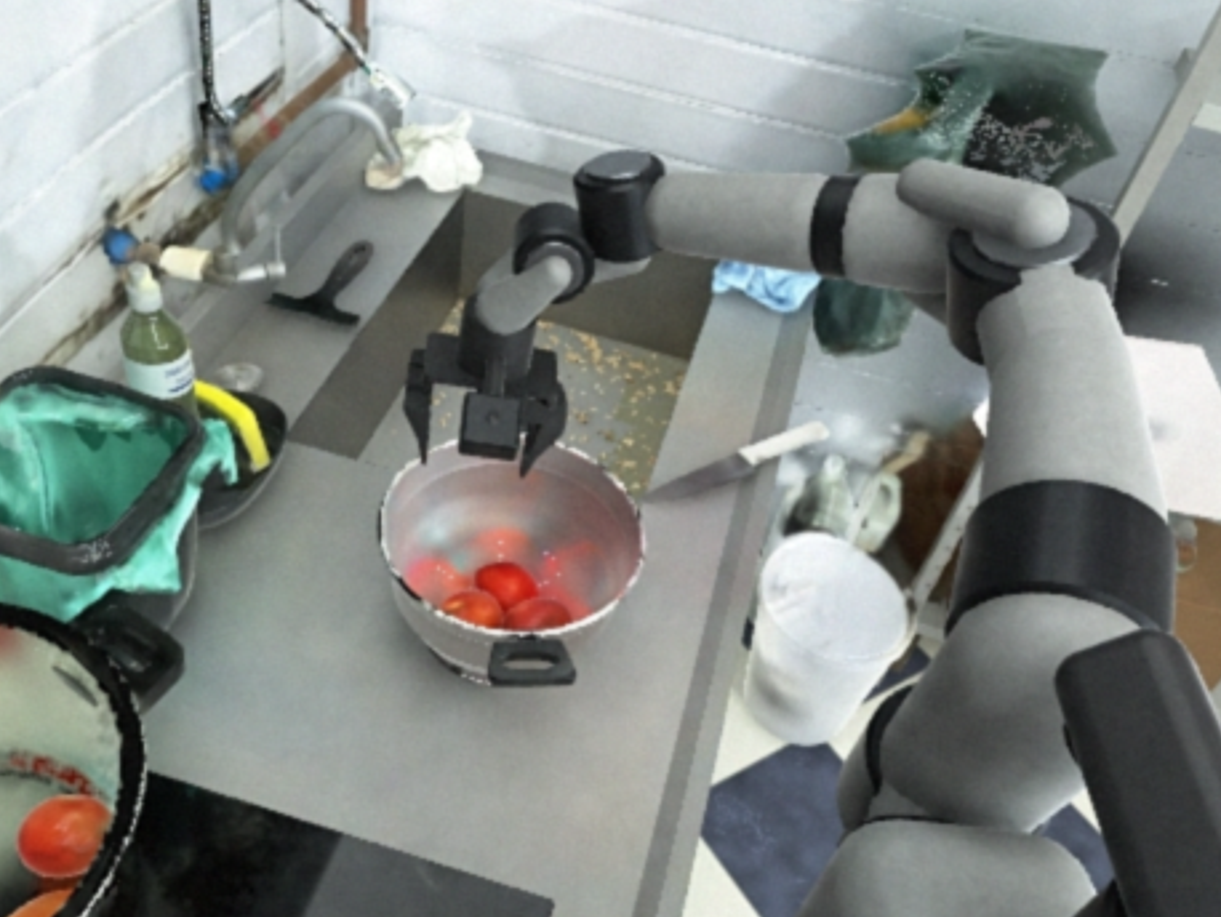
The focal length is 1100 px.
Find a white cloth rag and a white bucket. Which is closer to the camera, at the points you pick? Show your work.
White cloth rag: pixel (451, 158), depth: about 160.9 cm
White bucket: pixel (809, 587), depth: about 193.7 cm
Comparison: 160.9 < 193.7
Closer: white cloth rag
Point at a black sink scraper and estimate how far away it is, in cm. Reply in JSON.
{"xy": [305, 305], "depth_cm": 136.6}
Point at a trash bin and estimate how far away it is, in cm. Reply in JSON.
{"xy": [57, 537], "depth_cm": 98.5}
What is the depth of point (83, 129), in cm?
114.6
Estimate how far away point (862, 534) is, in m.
2.012
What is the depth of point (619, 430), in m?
1.599
